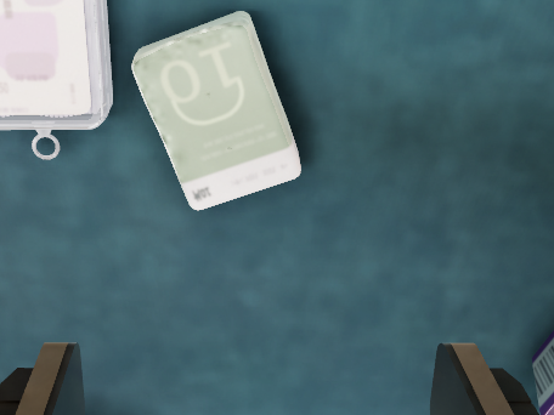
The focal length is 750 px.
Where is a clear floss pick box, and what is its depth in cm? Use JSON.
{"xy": [62, 24], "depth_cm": 29.5}
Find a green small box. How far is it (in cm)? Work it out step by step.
Pixel: (231, 131)
Endpoints: (186, 30), (245, 195)
Size in the image = sqrt((245 - 186)**2 + (195 - 30)**2) = 175 px
True size ~ 7.4 cm
Depth = focal length * true size / size in the image = 750 * 7.4 / 175 = 31.7 cm
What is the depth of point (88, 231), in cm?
35.7
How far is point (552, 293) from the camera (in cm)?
36.7
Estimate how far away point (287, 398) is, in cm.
39.2
